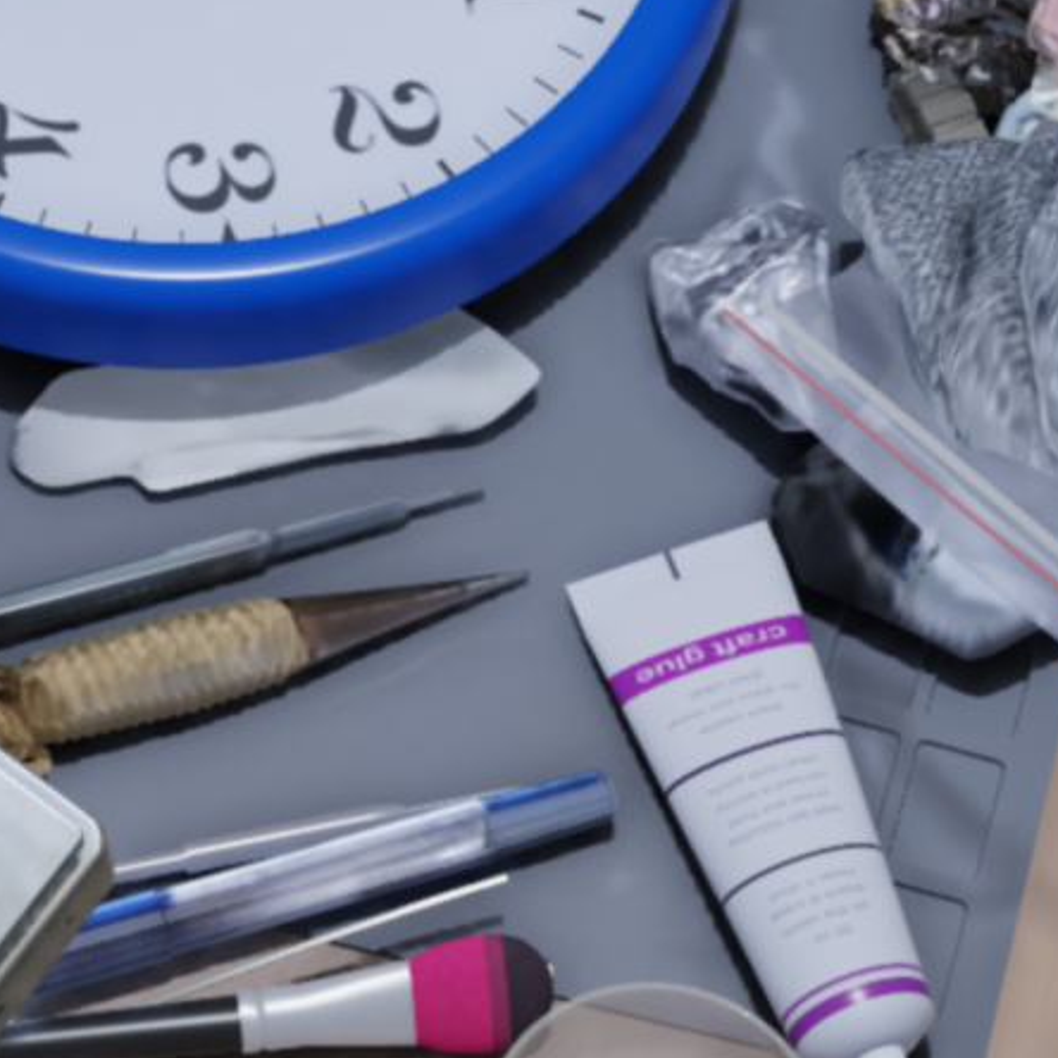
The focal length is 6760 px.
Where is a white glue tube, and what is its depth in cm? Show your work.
Position in the image: (839, 920)
Edges: (689, 839), (854, 772)
Span in pixels = sqrt((854 - 689)^2 + (839 - 772)^2) = 178 px
Physical span: about 3.6 cm
Distance from the camera = focal length * physical span / span in pixels = 6760 * 3.6 / 178 = 136.7 cm
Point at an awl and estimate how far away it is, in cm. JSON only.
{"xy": [313, 627], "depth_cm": 137.6}
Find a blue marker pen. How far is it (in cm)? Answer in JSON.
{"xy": [320, 885], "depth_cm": 134.7}
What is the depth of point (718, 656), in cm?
137.4
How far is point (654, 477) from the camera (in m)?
1.407
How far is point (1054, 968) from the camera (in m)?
1.364
